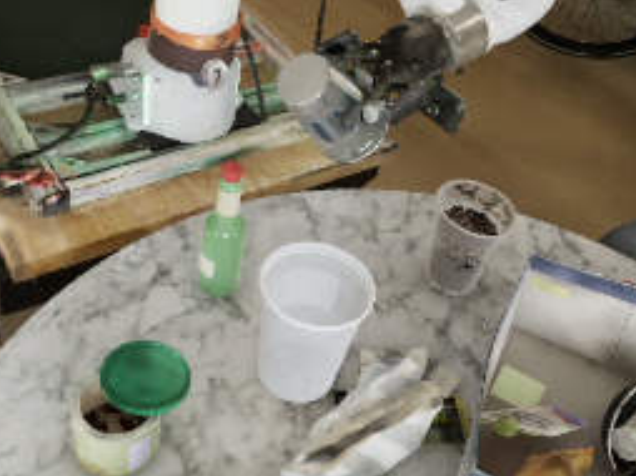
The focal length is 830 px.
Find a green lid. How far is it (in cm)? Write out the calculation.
Position in the image: (156, 372)
Endpoints: (100, 378), (189, 378)
Apparent size = 189 - 100 = 89 px
Real size ~ 8.3 cm
Distance from the camera = focal length * real size / apparent size = 830 * 8.3 / 89 = 77.4 cm
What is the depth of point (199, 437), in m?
0.82
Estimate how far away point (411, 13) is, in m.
1.01
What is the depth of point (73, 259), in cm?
104.2
